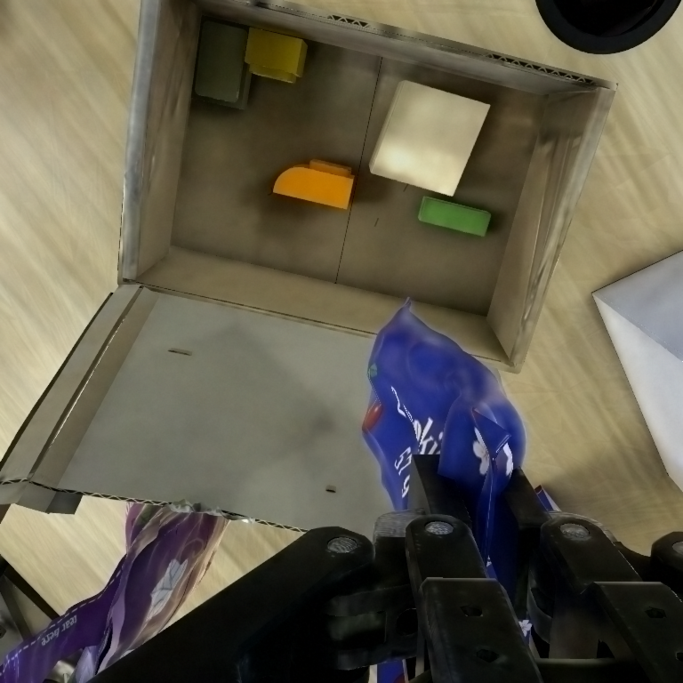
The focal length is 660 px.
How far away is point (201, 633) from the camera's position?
0.09 meters

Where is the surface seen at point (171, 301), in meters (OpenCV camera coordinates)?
(-0.092, -0.021, 0.356)

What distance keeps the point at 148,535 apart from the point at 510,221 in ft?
1.00

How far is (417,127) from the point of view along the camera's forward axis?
1.246ft

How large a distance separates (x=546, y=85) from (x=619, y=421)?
261mm

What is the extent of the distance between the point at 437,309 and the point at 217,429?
0.21 metres

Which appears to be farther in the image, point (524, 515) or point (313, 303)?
point (313, 303)

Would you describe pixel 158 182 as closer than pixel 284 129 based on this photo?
Yes

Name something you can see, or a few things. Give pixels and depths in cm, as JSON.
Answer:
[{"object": "packet", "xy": [460, 409], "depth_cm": 14.1}, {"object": "rounded orange brick", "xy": [337, 181], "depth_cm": 41.0}, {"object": "cube", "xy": [424, 152], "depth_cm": 38.4}, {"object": "green block", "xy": [447, 210], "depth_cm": 43.0}, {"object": "yellow brick", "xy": [266, 45], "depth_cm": 38.7}]

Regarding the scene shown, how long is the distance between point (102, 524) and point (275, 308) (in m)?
0.28

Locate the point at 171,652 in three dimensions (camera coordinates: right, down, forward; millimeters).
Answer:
(-22, 41, 86)

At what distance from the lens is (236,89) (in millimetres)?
403

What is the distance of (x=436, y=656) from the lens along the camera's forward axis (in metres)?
0.08

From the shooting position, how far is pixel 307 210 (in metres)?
0.45

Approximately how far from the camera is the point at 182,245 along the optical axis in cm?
45.9

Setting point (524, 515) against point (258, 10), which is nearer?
point (524, 515)

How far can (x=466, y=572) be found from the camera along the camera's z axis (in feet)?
0.34

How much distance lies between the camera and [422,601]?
3.68 inches
